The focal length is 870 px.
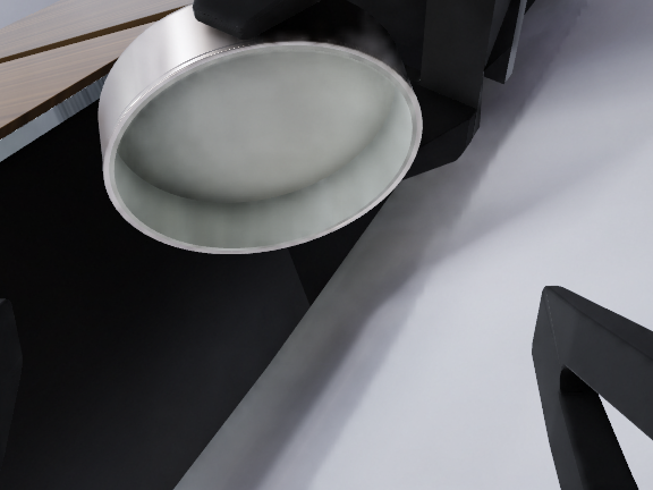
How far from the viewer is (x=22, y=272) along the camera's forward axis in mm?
569

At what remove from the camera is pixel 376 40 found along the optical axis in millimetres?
195

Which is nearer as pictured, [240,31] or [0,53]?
[240,31]

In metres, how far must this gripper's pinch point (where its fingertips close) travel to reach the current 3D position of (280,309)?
0.68

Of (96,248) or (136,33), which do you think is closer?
(96,248)

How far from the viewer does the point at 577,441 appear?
0.13m

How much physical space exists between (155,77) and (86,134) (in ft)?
1.53

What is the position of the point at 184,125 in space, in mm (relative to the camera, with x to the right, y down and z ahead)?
(-35, -30, 216)

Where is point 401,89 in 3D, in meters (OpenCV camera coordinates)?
(0.017, -0.035, 0.199)

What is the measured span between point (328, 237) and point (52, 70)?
0.34m

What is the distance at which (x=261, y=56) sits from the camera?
0.20 m

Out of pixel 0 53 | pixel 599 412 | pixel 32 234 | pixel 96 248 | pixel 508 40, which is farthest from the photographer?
pixel 0 53

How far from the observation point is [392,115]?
22.7 cm

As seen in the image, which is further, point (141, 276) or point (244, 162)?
point (141, 276)

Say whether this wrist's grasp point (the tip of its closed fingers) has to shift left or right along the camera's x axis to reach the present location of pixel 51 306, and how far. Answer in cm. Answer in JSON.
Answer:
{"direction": "left", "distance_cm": 17.9}

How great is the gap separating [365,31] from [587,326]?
0.09m

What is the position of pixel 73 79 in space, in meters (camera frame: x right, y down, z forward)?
(-0.181, -0.118, 0.613)

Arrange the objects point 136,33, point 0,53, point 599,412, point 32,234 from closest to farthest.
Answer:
point 599,412
point 32,234
point 136,33
point 0,53

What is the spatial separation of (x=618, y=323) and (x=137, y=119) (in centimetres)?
13.0

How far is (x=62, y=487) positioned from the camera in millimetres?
587

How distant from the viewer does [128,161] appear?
8.74 inches

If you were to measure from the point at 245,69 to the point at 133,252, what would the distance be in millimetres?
474

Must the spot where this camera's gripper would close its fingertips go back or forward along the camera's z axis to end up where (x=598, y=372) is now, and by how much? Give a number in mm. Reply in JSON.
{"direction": "back", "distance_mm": 26}

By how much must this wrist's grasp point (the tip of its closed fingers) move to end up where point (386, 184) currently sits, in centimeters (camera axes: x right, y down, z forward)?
(2.4, -2.9, 8.1)

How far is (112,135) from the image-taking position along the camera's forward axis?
189 mm

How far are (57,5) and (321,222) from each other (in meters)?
1.21

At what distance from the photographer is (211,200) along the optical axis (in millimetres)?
243
